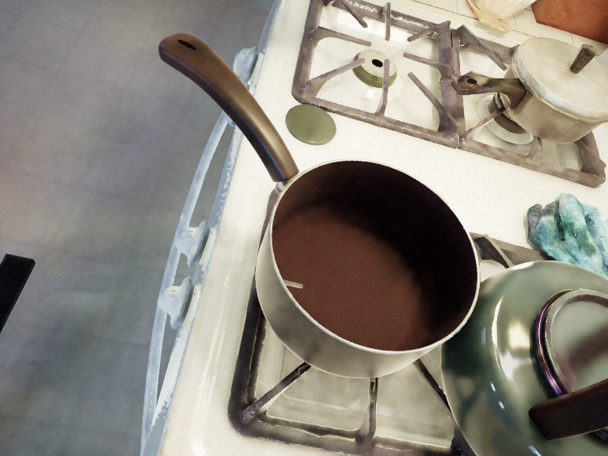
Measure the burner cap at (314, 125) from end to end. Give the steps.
Real size: about 6.7 cm
Endpoints: (285, 114), (335, 134)
Size in pixels = sqrt((335 - 285)^2 + (134 - 114)^2) = 54 px
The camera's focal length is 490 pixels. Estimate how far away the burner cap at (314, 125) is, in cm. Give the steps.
Depth = focal length * real size / size in pixels = 490 * 6.7 / 54 = 60.8 cm
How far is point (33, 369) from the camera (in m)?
1.236
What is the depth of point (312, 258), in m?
0.487
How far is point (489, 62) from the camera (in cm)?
83.3
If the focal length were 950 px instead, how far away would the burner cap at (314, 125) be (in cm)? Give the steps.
Depth = focal length * real size / size in pixels = 950 * 6.7 / 54 = 117.9 cm
